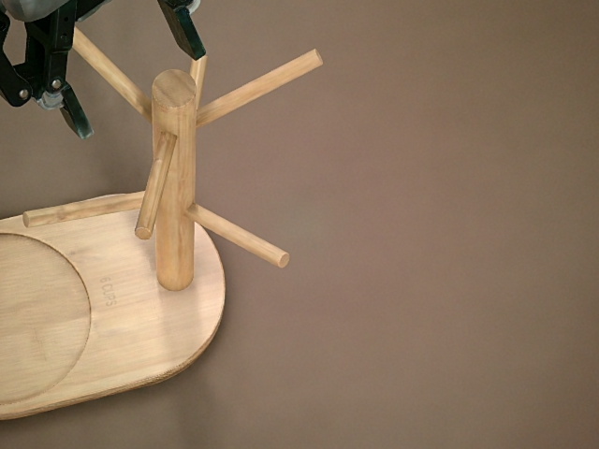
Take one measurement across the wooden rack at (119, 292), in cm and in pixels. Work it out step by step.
Actual span ≈ 15.7 cm
Edges: (24, 211), (289, 256)
Apparent span = √((289 - 24)² + (256 - 211)²) = 269 px
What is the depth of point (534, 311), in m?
1.504
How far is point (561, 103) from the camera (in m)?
1.563
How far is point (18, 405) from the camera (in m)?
1.450
